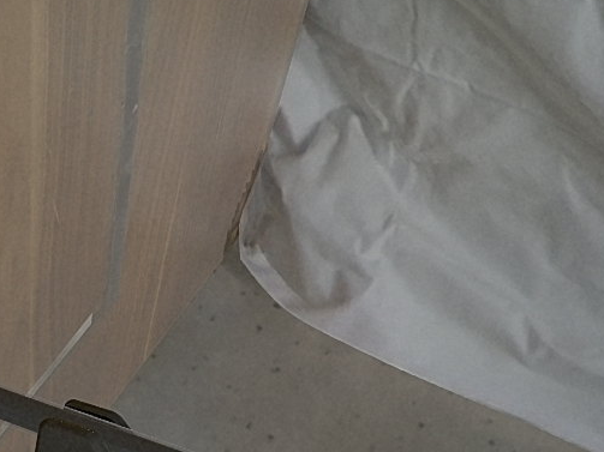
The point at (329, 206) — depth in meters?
0.958 meters
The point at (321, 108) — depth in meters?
0.974 meters
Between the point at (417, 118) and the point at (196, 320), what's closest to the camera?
the point at (417, 118)
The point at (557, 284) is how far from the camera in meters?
0.959 meters
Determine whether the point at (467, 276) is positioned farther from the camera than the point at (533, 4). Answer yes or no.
yes
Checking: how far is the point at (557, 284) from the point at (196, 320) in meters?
0.342 meters
